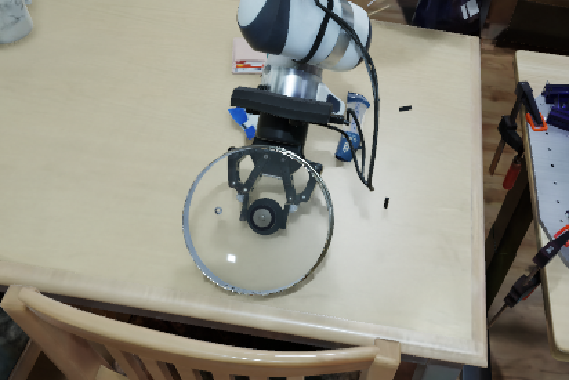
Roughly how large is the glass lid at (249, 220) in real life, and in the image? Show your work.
Real size ≈ 21.1 cm
Opposite edges: (182, 220), (333, 220)
Apparent size = 333 − 182 = 151 px
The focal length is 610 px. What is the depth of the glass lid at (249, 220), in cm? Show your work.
Depth = focal length × real size / apparent size = 610 × 21.1 / 151 = 85.2 cm
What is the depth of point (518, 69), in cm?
124.2
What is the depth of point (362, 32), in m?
0.798
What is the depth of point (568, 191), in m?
1.009
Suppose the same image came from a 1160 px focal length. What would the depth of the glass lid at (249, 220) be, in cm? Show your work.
Depth = focal length × real size / apparent size = 1160 × 21.1 / 151 = 162.1 cm
